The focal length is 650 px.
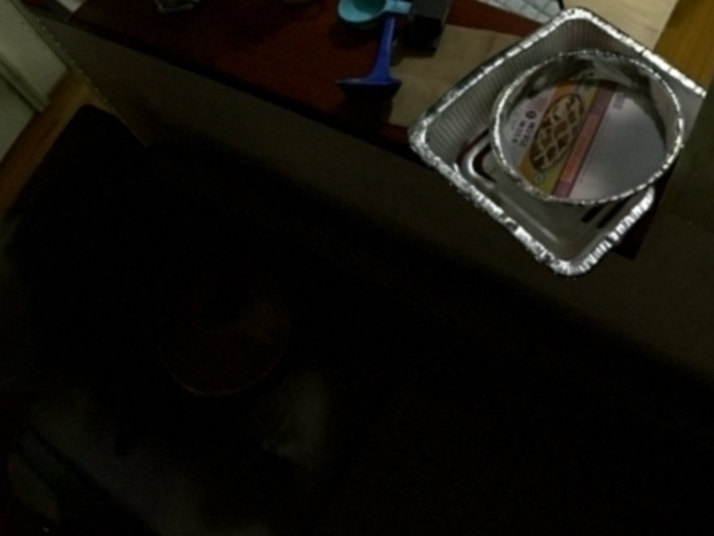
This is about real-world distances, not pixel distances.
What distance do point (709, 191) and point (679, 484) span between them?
763mm

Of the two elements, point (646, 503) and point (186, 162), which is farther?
point (186, 162)

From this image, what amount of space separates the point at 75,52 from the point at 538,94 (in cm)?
123.2

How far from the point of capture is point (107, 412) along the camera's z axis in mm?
1456

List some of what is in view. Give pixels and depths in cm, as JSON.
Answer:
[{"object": "round foil pan", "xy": [594, 102], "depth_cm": 75.7}]

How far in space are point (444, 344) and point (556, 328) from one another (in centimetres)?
24.5

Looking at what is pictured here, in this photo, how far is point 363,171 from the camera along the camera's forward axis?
116.5 centimetres

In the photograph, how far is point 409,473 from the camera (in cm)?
126.2

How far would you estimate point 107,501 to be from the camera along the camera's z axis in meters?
1.441

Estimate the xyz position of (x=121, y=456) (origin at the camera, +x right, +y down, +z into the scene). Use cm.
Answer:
(-55.3, 42.7, 140.7)

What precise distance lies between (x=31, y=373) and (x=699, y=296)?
1481 millimetres

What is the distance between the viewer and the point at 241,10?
3.192 ft

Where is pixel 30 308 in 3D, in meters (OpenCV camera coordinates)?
(-0.783, 0.091, 1.433)

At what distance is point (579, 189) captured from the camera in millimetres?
713

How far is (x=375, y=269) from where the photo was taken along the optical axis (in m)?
1.266

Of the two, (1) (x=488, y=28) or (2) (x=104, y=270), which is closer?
(1) (x=488, y=28)

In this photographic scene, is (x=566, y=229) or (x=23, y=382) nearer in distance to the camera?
(x=566, y=229)

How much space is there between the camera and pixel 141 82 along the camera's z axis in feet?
4.670
